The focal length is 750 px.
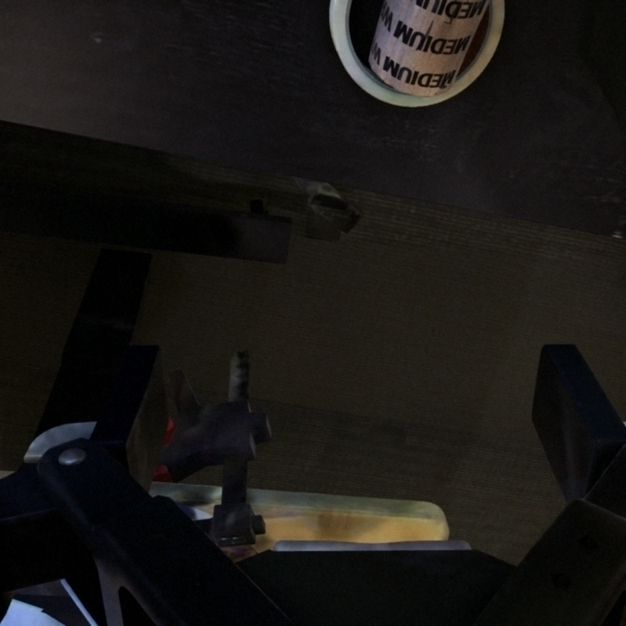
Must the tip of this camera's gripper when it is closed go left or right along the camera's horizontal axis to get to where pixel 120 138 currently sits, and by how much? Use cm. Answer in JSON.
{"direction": "left", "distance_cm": 12.6}

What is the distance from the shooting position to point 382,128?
1.523ft

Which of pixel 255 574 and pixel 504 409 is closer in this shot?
pixel 255 574

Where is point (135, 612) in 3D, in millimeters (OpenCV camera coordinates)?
(-27, 45, 113)

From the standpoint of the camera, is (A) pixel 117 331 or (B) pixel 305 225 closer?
(A) pixel 117 331

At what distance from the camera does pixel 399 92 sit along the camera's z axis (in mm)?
430

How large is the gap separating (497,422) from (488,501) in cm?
21.9

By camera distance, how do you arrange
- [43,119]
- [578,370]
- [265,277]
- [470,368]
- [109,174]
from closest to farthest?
[578,370] → [43,119] → [109,174] → [265,277] → [470,368]

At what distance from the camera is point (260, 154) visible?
0.467 metres

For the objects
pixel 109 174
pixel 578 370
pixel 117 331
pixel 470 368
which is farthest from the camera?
pixel 470 368

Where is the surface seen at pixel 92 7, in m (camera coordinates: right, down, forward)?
(-0.122, -0.170, 0.418)

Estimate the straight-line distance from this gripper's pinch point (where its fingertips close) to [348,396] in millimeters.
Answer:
1299

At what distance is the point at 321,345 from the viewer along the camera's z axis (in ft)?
4.622

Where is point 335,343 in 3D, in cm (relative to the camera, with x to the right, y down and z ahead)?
(4.3, 5.8, 140.9)

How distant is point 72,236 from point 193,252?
7.28 inches

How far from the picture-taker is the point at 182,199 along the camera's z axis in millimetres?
1244

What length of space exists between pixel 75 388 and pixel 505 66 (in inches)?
25.01

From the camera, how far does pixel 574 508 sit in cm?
11.1

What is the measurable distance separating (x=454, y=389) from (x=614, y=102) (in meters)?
1.058

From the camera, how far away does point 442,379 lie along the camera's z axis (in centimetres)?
146.9

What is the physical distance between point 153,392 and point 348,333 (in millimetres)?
1245

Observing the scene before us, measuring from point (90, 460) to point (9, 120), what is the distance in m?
0.376

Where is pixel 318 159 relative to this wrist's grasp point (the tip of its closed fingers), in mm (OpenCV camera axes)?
(-6, -106, 287)

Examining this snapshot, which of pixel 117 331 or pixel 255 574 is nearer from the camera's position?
pixel 255 574

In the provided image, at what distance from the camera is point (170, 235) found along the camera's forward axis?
1.167 m

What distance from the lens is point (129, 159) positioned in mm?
1203

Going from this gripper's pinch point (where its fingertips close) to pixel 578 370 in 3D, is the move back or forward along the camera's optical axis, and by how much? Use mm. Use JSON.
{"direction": "back", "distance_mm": 28}
